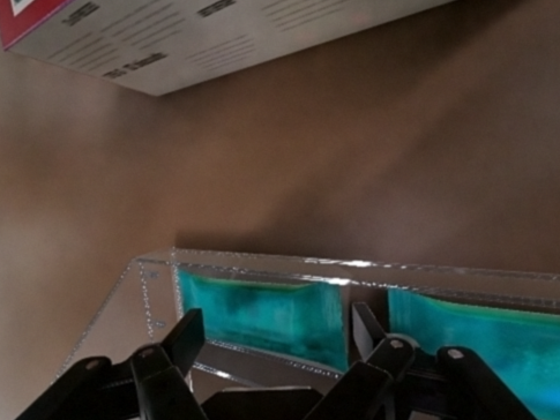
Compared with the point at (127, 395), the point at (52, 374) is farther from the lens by 0.276 m.
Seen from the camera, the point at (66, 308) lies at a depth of 0.324 m.
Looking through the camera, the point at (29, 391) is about 0.425 m away.
